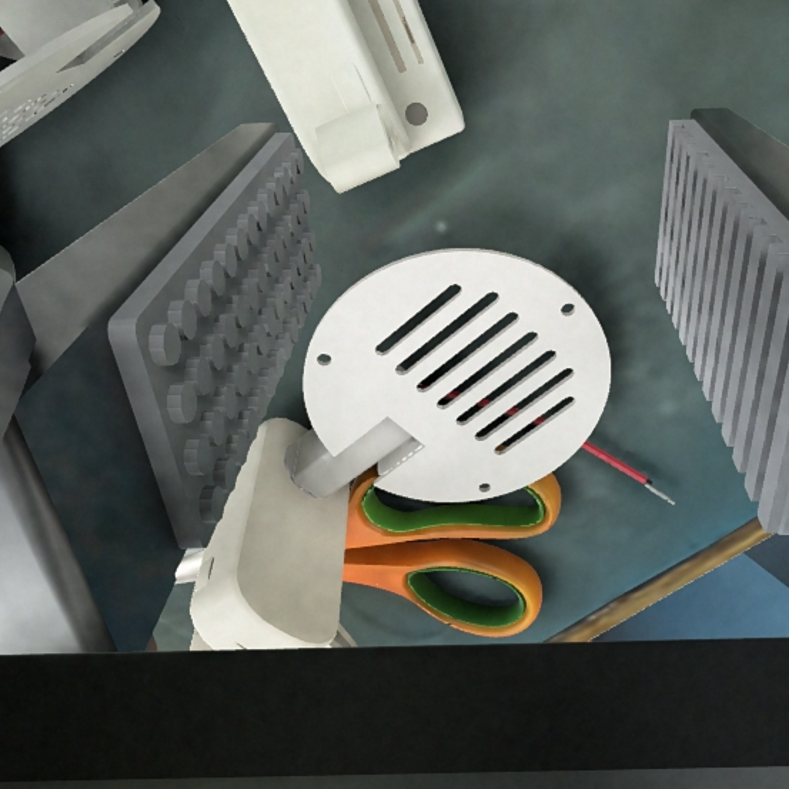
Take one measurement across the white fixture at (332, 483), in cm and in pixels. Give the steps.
True size: about 13.0 cm
Opposite edges: (189, 610), (563, 281)
Apparent size = sqrt((563 - 189)^2 + (610 - 281)^2) = 498 px
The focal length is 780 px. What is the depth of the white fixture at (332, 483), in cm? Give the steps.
Distance from the camera = focal length * true size / apparent size = 780 * 13.0 / 498 = 20.4 cm
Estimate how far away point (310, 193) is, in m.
0.212
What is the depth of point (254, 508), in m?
0.220
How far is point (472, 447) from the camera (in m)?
0.227
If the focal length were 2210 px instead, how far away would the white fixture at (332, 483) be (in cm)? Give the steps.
Distance from the camera = focal length * true size / apparent size = 2210 * 13.0 / 498 = 57.7 cm
